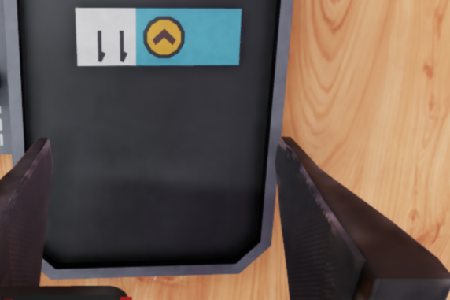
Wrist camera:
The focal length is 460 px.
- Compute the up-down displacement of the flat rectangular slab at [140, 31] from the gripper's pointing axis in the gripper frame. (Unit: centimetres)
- 4.5 centimetres up
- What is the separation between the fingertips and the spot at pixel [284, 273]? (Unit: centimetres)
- Approx. 17.0 centimetres
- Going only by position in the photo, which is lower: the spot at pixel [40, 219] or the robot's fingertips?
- The spot at pixel [40, 219]
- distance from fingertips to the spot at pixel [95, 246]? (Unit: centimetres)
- Approx. 7.6 centimetres
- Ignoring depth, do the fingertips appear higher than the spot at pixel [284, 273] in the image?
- Yes
